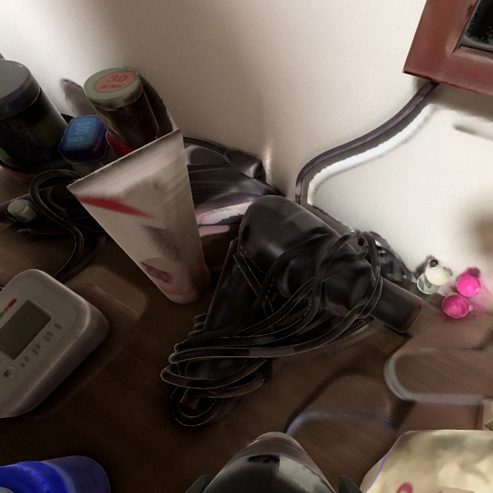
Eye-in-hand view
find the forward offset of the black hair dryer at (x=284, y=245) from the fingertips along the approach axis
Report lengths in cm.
Roughly 14.6 centimetres
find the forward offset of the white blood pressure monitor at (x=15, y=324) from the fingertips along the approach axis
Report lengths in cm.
Roughly 14.8 centimetres
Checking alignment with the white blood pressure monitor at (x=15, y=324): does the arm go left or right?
Left
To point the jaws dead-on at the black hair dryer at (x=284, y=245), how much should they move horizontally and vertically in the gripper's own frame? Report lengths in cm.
Right by 0.7 centimetres; up by 8.3 centimetres
